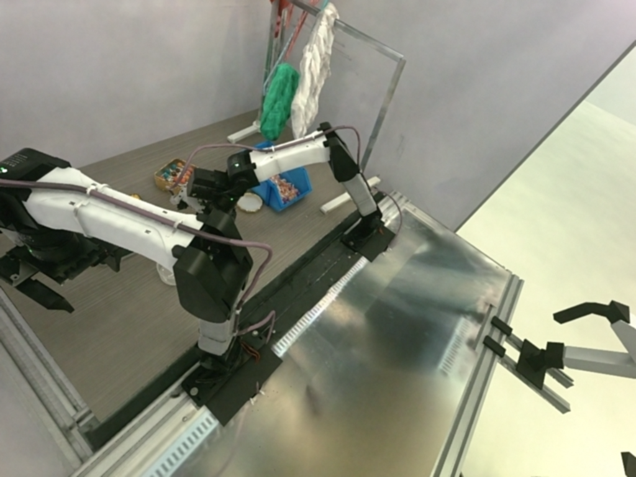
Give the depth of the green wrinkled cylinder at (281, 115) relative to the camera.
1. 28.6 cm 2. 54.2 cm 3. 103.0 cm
3. 103.0 cm
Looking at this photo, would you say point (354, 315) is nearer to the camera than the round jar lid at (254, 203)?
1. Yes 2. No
1. Yes
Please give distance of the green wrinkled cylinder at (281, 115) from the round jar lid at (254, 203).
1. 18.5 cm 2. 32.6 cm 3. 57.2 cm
2. 32.6 cm
